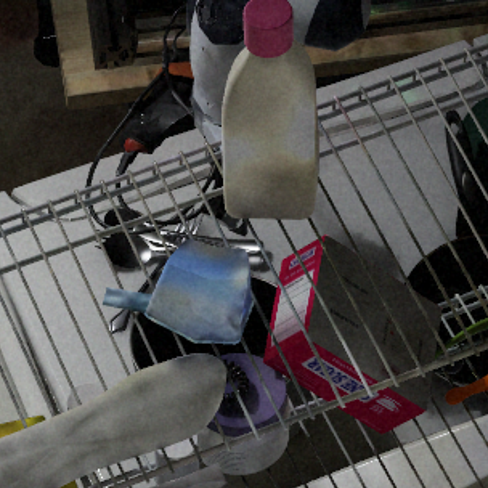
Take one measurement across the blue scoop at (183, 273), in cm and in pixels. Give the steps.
Physical size: about 7.9 cm
Edge pixels: (172, 330), (190, 239)
Apparent size = sqrt((190 - 172)^2 + (330 - 239)^2) = 93 px
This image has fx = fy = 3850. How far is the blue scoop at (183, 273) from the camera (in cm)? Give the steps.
Distance = focal length * physical size / apparent size = 3850 * 7.9 / 93 = 327.0 cm
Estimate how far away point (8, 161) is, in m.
5.424
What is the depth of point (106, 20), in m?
4.512
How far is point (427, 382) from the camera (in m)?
3.629
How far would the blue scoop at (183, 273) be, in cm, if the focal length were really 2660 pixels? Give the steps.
Distance = focal length * physical size / apparent size = 2660 * 7.9 / 93 = 226.0 cm
